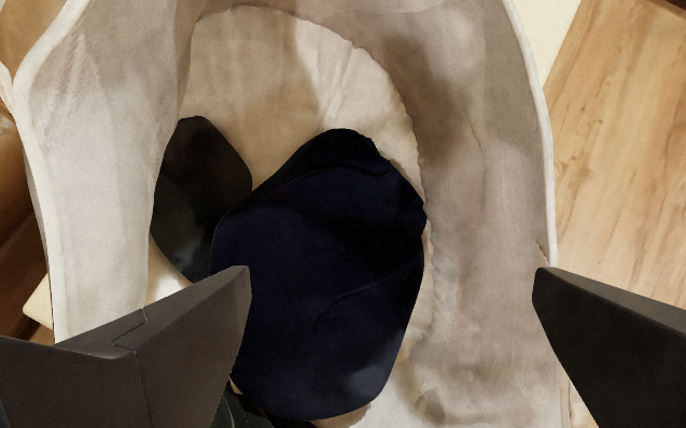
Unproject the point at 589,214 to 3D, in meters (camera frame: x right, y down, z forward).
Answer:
(0.654, 0.004, 1.155)

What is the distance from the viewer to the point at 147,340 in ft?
0.203

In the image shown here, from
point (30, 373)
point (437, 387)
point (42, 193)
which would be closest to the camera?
point (30, 373)

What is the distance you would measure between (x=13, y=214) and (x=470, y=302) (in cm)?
70.2

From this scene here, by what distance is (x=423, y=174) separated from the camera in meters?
0.459

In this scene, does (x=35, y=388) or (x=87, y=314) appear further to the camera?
(x=87, y=314)

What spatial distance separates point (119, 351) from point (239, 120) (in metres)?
0.522

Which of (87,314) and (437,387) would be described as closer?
(87,314)

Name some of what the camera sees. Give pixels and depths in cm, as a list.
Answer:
- navy garment (364, 214): 43.4 cm

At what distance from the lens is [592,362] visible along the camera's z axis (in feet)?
0.283

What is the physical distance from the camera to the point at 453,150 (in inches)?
15.89

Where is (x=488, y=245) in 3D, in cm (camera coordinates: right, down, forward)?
(11.4, 2.6, 33.7)

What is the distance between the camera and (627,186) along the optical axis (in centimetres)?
119.3

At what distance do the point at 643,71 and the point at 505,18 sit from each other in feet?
4.493

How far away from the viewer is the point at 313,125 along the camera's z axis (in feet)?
1.787

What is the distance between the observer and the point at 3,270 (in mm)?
672

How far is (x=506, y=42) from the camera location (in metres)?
0.245

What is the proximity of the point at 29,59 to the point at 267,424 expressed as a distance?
1.154 ft
